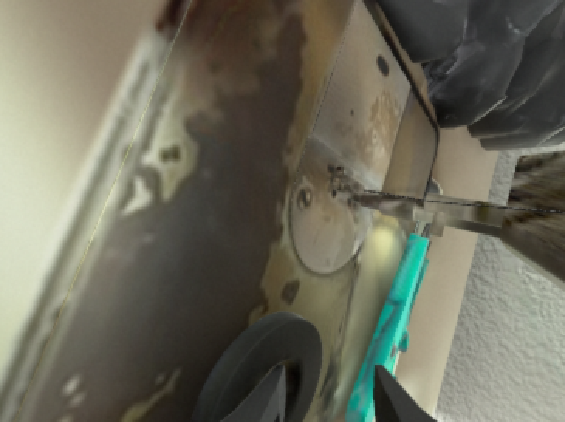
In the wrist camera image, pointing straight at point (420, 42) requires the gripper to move up.
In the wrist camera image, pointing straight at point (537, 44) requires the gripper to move up.
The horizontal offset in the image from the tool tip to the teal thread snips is 4 centimetres right.
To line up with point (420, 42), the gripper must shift right.
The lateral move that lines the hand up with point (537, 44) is 12 centimetres right.
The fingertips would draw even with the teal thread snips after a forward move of 7 centimetres.
